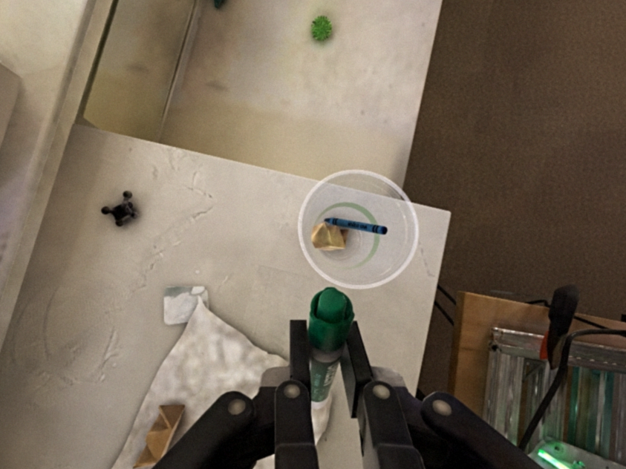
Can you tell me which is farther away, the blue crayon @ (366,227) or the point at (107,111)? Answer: the point at (107,111)
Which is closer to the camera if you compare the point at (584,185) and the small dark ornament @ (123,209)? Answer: the small dark ornament @ (123,209)
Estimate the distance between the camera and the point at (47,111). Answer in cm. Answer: 28.2 centimetres
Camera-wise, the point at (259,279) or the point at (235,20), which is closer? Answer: the point at (259,279)
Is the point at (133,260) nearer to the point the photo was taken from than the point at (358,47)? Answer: yes
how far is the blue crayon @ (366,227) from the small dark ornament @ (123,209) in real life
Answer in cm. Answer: 25.8 centimetres
